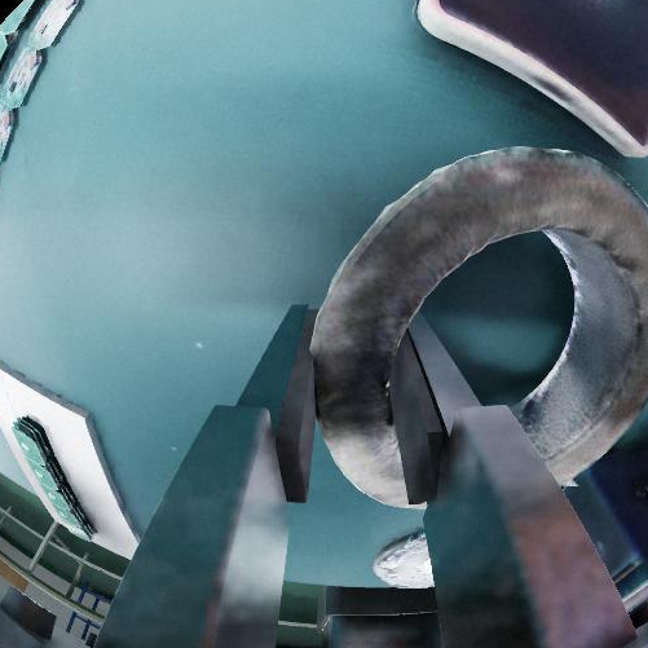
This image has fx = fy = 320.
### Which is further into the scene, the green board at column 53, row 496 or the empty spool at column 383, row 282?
I think the green board.

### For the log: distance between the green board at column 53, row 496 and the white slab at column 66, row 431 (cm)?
Around 8.5 cm, point to point.

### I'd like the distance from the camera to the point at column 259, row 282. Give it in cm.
I'd estimate 10.2 cm.

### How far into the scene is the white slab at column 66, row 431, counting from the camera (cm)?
13.8 cm from the camera.

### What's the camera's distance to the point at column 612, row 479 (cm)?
Approximately 10.9 cm.

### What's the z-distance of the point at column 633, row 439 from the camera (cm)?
The point at column 633, row 439 sits about 12.6 cm away.

